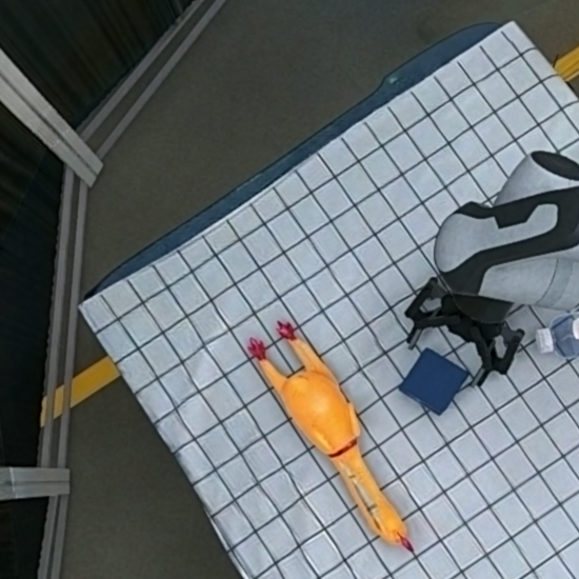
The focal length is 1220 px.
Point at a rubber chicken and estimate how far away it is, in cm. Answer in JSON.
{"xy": [325, 430], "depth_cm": 152.1}
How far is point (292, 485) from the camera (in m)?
1.573
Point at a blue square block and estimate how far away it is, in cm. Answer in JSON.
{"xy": [427, 385], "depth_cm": 153.7}
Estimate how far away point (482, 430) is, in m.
1.575
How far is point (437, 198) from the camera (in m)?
1.631
